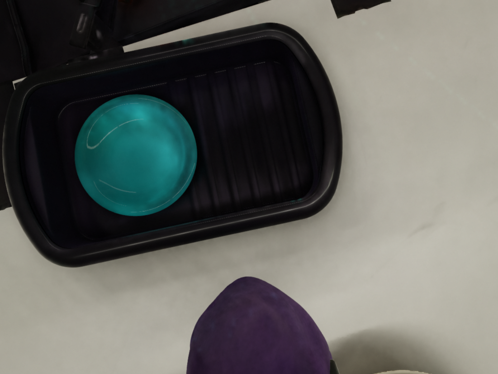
To grasp the teal plate at (128, 134), the jaws have to slide left.
By my estimate, the teal plate at (128, 134) is 21.0 cm from the camera.
In the wrist camera frame, the gripper points at the teal plate at (128, 134) by going up.
